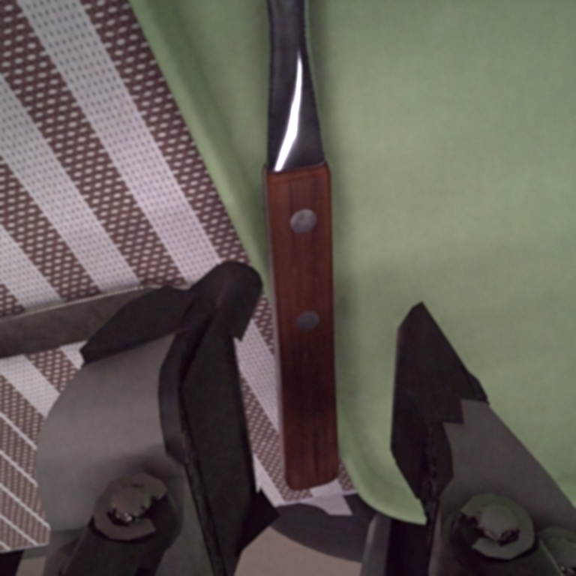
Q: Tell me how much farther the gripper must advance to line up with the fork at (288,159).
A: 1.4 cm.
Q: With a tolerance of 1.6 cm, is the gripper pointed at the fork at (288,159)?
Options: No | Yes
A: No
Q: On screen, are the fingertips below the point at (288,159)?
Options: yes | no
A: yes
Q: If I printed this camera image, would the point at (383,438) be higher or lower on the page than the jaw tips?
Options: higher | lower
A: lower
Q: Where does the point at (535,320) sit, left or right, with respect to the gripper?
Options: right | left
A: right
